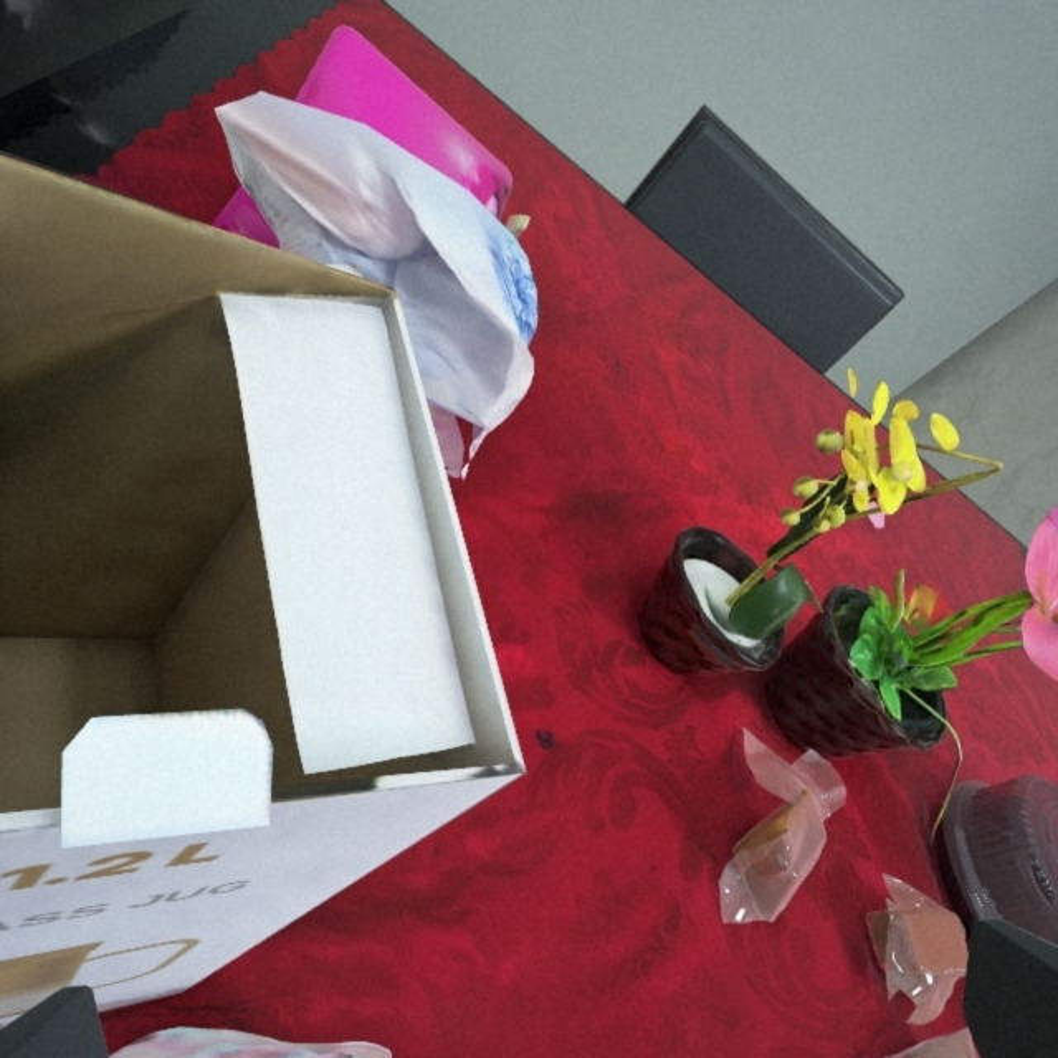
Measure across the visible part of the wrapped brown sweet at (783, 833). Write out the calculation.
Real size ≈ 11.7 cm
Opposite edges: (770, 922), (794, 762)
Size in pixels = sqrt((794 - 770)^2 + (922 - 762)^2) = 162 px
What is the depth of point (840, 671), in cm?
64.5
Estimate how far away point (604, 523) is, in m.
0.721
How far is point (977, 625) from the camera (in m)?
0.629
